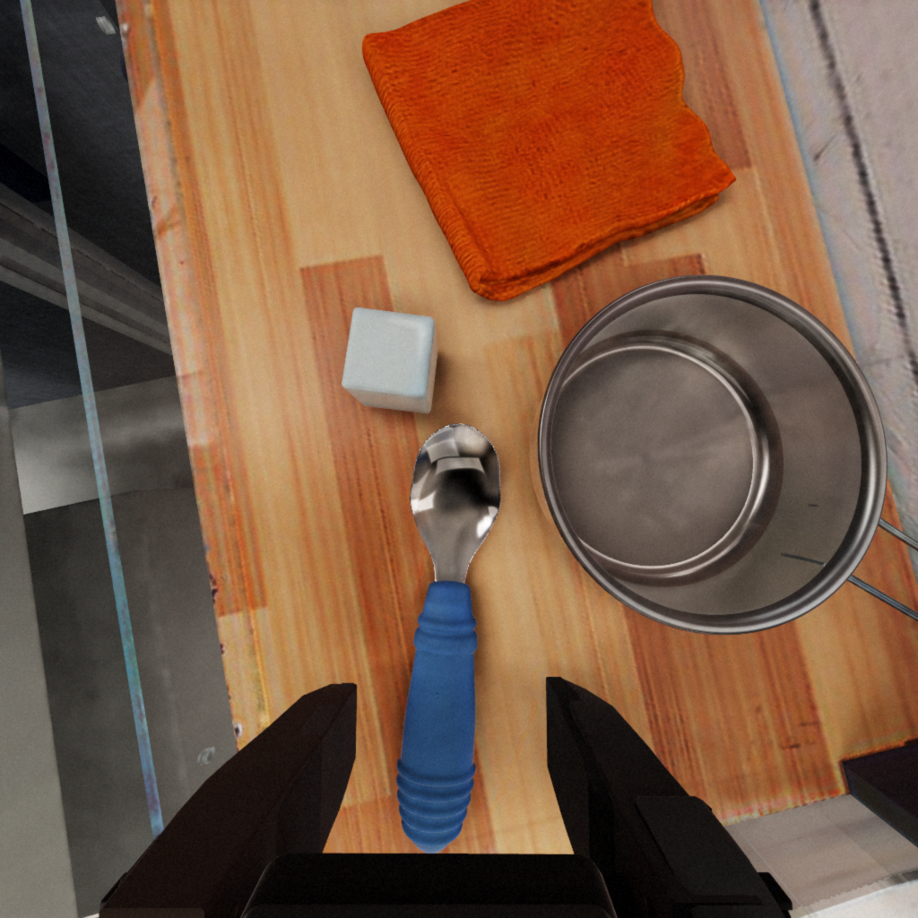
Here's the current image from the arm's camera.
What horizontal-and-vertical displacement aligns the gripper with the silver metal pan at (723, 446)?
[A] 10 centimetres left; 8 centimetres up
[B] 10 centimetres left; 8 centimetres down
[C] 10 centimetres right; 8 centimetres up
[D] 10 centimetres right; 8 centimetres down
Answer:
C
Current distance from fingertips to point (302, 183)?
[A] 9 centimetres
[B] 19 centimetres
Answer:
B
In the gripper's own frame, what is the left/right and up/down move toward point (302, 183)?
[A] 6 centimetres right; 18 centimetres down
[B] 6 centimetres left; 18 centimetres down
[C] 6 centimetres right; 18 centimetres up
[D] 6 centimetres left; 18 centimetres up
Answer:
D
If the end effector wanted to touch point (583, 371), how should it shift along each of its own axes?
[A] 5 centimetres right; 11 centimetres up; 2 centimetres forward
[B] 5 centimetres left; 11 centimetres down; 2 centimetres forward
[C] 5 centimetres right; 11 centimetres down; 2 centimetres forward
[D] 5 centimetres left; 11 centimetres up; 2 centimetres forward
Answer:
A
